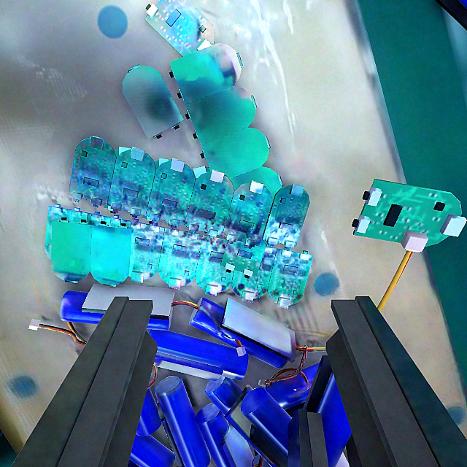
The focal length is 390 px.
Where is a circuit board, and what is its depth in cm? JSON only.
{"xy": [169, 190], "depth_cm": 23.8}
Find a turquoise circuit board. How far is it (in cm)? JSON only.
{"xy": [210, 83], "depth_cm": 22.5}
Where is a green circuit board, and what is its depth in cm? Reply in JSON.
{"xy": [390, 202], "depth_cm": 14.8}
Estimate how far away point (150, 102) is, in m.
0.229
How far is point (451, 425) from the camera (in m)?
0.079
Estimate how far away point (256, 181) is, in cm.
23.9
